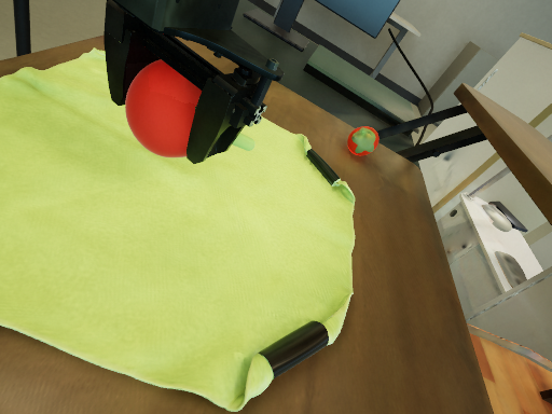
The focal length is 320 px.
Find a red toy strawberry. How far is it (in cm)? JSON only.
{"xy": [360, 139], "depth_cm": 40.0}
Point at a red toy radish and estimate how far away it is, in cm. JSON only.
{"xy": [157, 83], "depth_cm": 15.3}
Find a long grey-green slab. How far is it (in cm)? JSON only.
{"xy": [398, 110], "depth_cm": 92.0}
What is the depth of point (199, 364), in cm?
15.6
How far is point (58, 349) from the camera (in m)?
0.138
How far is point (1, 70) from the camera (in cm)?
23.5
